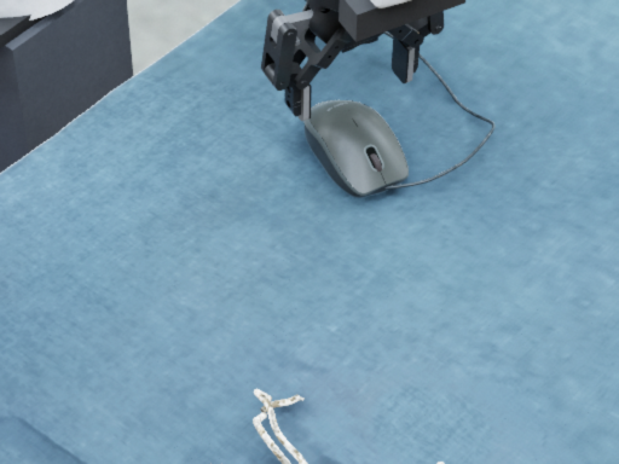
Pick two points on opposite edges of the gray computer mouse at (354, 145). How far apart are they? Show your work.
True span ~ 6.4 cm
Edges: (322, 167), (388, 124)
Span in pixels = sqrt((388 - 322)**2 + (167 - 124)**2) = 79 px
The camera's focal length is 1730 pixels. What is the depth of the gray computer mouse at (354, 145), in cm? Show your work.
Distance = focal length * true span / span in pixels = 1730 * 6.4 / 79 = 140.2 cm
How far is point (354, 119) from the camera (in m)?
1.390
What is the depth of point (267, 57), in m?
1.303
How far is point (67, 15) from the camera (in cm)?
154.0
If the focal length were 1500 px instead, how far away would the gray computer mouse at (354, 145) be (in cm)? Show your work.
Distance = focal length * true span / span in pixels = 1500 * 6.4 / 79 = 121.5 cm
